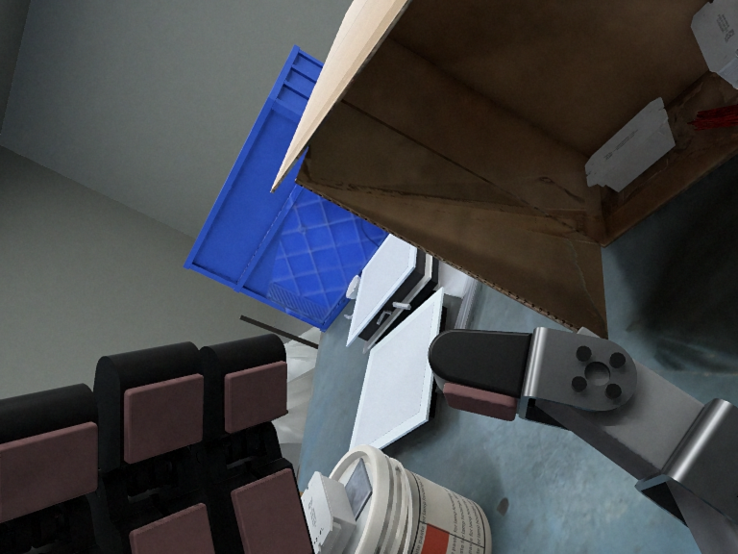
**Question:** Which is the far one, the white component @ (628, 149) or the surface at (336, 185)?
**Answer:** the white component @ (628, 149)

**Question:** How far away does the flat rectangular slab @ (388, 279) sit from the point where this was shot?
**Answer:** approximately 83.8 cm

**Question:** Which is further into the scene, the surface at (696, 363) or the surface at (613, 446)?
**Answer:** the surface at (696, 363)

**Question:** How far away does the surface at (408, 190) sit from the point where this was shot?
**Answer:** approximately 41.3 cm

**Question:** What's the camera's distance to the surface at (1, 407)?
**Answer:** approximately 14.2 cm

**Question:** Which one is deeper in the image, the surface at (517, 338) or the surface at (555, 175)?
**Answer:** the surface at (555, 175)

